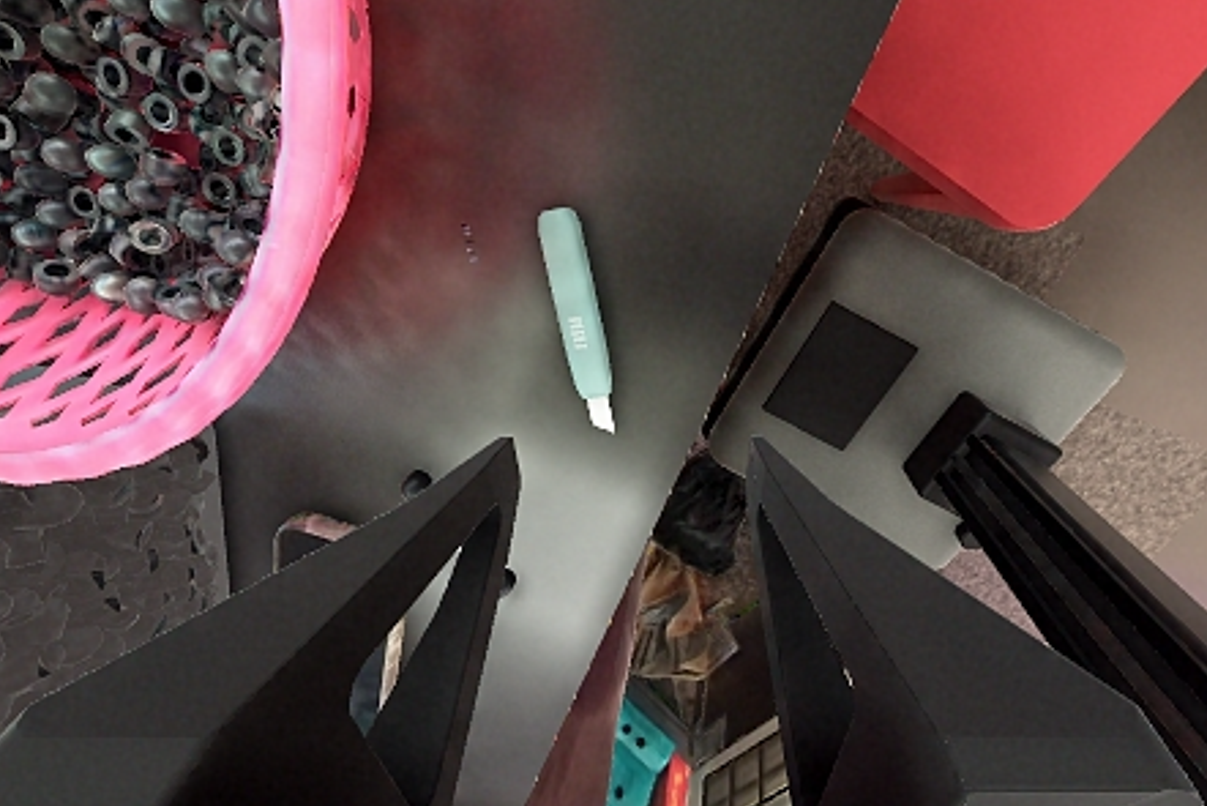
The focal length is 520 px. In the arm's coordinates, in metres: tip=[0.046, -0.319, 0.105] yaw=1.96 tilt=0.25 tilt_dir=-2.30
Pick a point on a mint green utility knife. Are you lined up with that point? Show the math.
Mint green utility knife: at (588, 337)
Going straight down, the gripper lands at: (677, 321)
Offset right in the picture ≈ -0.038 m
Offset up in the picture ≈ -0.005 m
Picture right, in the arm's axes = (cos(yaw), sin(yaw)) = (cos(1.96), sin(1.96)) = (-0.379, 0.925)
Picture up, in the arm's axes = (-sin(yaw), cos(yaw)) = (-0.925, -0.379)
Move = offset right × picture right + offset up × picture up = -0.038 × (-0.379, 0.925) + (-0.005) × (-0.925, -0.379) = (0.019, -0.033) m
New position = tip + move = (0.046, -0.319) + (0.019, -0.033) = (0.065, -0.352) m
Length of the move = √(0.019² + (-0.033)²) = 0.038 m
Lined up (within 0.02 m)? 0.038 ≥ 0.02, so no
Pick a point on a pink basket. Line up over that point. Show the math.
Pink basket: at (329, 50)
Going straight down, the gripper lands at: (677, 321)
Offset right in the picture ≈ -0.071 m
Offset up in the picture ≈ 0.088 m
Picture right, in the arm's axes = (cos(yaw), sin(yaw)) = (cos(1.96), sin(1.96)) = (-0.379, 0.925)
Picture up, in the arm's axes = (-sin(yaw), cos(yaw)) = (-0.925, -0.379)
Move = offset right × picture right + offset up × picture up = -0.071 × (-0.379, 0.925) + 0.088 × (-0.925, -0.379) = (-0.054, -0.099) m
New position = tip + move = (0.046, -0.319) + (-0.054, -0.099) = (-0.008, -0.418) m
Length of the move = √((-0.054)² + (-0.099)²) = 0.113 m
Lined up before the move (within 0.02 m)? 0.113 ≥ 0.02, so no
